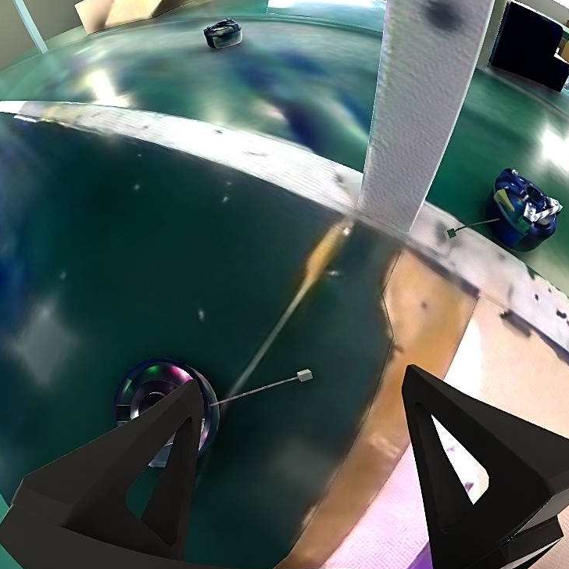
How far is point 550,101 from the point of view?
1.096ft

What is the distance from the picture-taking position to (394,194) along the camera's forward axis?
186 millimetres

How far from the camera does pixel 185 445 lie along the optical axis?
93mm

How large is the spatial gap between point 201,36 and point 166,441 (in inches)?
27.71

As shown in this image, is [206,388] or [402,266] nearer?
[206,388]

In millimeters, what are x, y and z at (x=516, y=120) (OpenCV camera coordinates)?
(313, -233, 290)

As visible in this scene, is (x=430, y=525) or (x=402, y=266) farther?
(x=402, y=266)

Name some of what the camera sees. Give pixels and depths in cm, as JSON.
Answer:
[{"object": "short dark cylinder", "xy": [220, 33], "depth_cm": 38.3}, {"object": "blue cylinder", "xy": [510, 213], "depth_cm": 17.7}]

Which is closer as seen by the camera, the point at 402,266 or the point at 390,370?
the point at 390,370

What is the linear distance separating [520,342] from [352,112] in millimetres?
270

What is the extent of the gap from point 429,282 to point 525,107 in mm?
409

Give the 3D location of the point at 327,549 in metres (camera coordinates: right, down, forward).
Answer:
(0.025, 0.149, 0.124)

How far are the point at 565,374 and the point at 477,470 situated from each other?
10.5 centimetres

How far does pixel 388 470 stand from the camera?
143 millimetres

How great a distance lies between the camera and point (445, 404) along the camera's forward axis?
0.07 meters

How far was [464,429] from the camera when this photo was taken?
0.06m

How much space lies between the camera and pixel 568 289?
0.18 meters

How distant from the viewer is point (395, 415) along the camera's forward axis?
157mm
